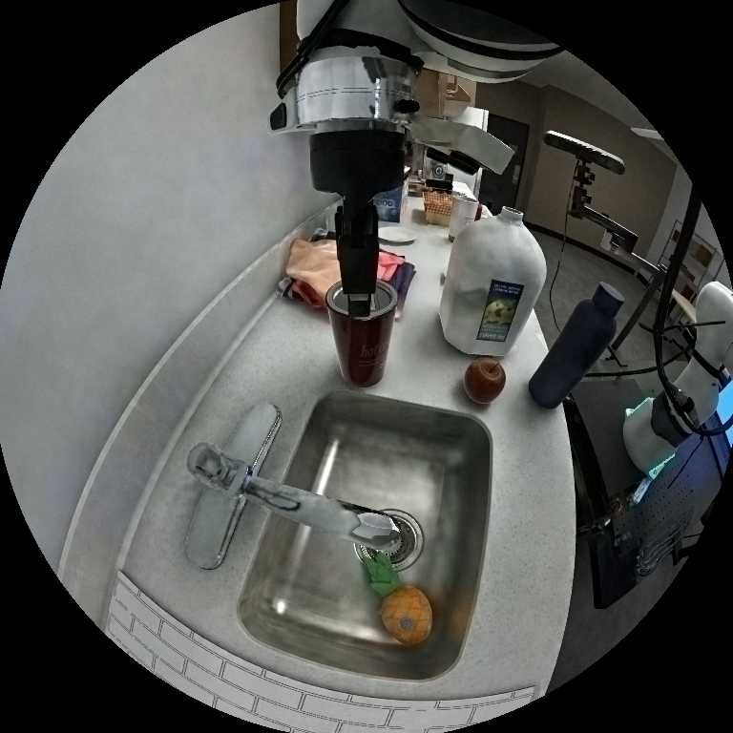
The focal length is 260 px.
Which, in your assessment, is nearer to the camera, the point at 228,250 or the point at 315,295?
the point at 228,250

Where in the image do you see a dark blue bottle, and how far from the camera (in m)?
(579, 351), 0.264 m

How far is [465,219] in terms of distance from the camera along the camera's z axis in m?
0.690

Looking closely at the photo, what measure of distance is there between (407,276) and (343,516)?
21.21 inches

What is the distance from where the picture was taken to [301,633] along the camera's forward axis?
0.227m

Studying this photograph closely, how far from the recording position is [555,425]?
33.7 cm

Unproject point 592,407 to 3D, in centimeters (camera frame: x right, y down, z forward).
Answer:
(48.4, 8.7, 39.9)

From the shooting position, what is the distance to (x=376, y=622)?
26.6 centimetres

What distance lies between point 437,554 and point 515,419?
0.261m

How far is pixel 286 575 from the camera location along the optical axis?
31.4cm

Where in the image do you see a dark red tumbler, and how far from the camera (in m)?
(370, 348), 0.318 m

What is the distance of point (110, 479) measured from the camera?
19.2cm

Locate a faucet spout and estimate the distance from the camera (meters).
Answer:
[378, 531], 0.135 meters

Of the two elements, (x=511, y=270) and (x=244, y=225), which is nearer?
(x=511, y=270)

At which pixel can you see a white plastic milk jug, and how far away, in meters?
(510, 269), 0.299 meters

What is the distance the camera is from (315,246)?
53.2 centimetres

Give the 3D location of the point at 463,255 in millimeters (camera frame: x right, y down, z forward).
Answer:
(142, -163, 337)

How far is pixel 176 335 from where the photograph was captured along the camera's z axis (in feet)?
1.037

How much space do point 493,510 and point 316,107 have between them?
16.79 inches

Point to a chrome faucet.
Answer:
[216,462]

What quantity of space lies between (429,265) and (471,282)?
34.6cm

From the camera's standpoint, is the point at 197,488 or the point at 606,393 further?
the point at 606,393
